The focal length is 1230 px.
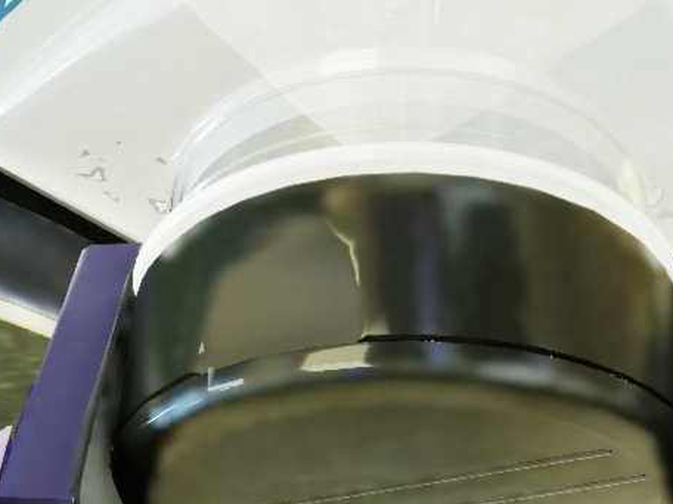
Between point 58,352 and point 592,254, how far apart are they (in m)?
0.049

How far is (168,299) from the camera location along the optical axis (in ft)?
0.355

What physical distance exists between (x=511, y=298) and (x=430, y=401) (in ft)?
0.034

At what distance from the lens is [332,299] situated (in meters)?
0.098

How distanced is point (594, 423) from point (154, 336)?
3.8 cm

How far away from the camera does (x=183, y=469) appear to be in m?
0.108

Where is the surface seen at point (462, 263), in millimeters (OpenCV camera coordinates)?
(10, 1, 98)

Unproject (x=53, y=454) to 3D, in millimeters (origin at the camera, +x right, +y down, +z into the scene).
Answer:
(-23, 17, 103)

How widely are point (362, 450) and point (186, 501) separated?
0.020 meters

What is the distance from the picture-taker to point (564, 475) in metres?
0.107

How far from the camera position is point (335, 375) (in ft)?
0.308

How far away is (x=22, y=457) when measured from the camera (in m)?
0.103

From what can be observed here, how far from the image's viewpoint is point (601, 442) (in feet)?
0.333

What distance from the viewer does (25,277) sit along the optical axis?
270mm

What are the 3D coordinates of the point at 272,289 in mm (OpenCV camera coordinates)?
(-5, 3, 101)

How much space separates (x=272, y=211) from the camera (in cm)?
10.4
